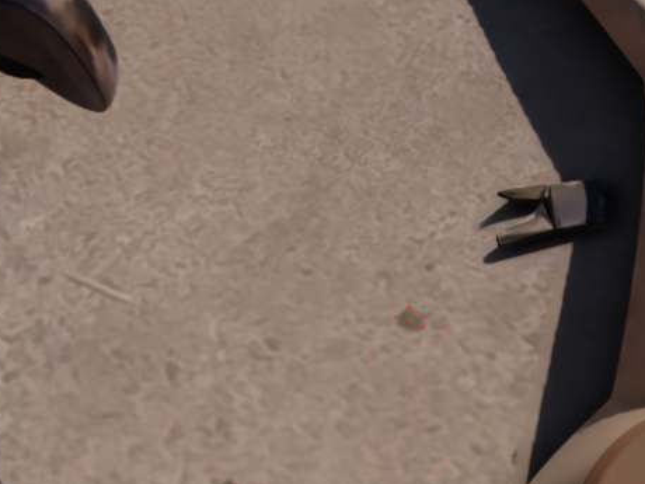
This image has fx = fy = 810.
the metal fork clip at column 584, row 198 depth from viewpoint (mm) ... 324
Euclidean distance the metal fork clip at column 584, row 198 to the point at column 62, row 178 (mm) ... 240
measured distance the point at column 488, row 9 to the point at column 562, row 295 (mm) ... 166
estimated depth of the point at column 488, row 9 (mm) ... 406
